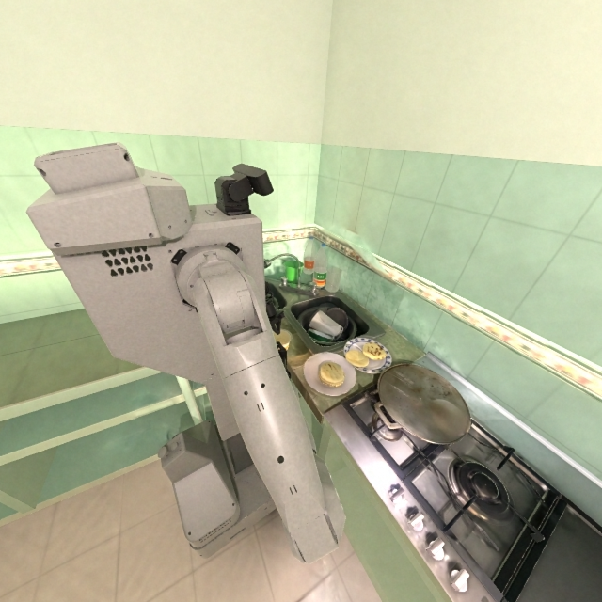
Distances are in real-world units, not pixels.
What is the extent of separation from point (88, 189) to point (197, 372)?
49.8 cm

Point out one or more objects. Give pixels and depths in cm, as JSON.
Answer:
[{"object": "sink", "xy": [327, 299], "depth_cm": 150.6}, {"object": "round metal griddle", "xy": [433, 411], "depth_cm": 82.9}, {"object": "yellow flatbread", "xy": [328, 369], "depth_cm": 95.0}, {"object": "blue patterned plate", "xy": [359, 343], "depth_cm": 114.6}, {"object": "white plate", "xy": [308, 372], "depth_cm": 98.1}]

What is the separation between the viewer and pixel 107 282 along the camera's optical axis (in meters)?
0.454

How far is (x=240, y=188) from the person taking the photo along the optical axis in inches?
21.46

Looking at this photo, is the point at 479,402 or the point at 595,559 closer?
the point at 595,559

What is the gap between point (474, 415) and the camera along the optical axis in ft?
2.851

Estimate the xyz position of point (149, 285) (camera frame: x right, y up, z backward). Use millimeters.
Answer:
(-322, 33, -496)

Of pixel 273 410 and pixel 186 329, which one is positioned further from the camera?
pixel 186 329

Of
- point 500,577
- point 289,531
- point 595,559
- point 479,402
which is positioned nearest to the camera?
point 289,531

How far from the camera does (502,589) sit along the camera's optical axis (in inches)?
20.61

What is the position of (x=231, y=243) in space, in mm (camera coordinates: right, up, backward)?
(-163, 136, -552)

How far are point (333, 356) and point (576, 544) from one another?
0.814 metres

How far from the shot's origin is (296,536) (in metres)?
0.370

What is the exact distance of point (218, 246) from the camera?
1.722 feet

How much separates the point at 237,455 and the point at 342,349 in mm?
725

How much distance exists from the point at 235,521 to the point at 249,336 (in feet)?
3.787

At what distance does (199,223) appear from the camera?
497mm

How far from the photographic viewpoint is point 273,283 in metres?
1.588
